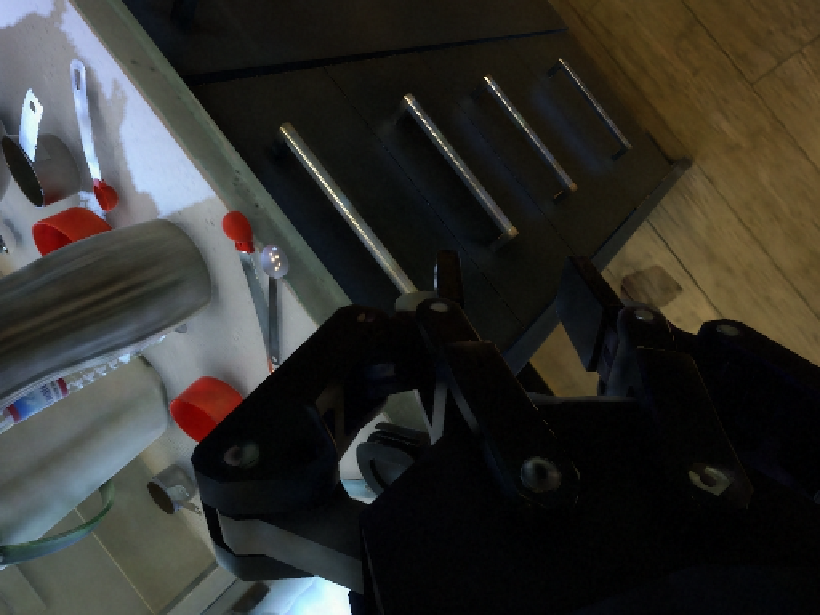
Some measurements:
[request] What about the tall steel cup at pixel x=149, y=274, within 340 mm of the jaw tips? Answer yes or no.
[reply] yes
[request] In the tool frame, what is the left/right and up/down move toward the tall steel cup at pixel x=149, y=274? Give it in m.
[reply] Go 0.210 m left and 0.072 m down.
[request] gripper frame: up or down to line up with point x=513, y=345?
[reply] Move the gripper down.
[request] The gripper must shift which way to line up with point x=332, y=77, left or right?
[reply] Left.
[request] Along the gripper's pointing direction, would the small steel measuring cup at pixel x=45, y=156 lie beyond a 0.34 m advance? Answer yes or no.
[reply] no
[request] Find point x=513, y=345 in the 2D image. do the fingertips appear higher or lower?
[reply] In the 2D image, the fingertips appear higher than point x=513, y=345.
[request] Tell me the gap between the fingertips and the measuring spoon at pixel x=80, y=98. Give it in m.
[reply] Roughly 0.357 m.
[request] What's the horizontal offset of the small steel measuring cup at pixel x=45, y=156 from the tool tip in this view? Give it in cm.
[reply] My estimate is 33.4 cm left.
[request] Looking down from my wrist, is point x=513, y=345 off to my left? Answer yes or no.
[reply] no
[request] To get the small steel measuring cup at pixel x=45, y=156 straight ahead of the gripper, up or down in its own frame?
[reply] It's down in the gripper's frame.
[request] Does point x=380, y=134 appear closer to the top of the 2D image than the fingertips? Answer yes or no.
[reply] Yes.
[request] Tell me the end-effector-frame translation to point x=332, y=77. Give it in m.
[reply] It's 0.112 m left, 0.029 m up and 0.360 m forward in the gripper's frame.
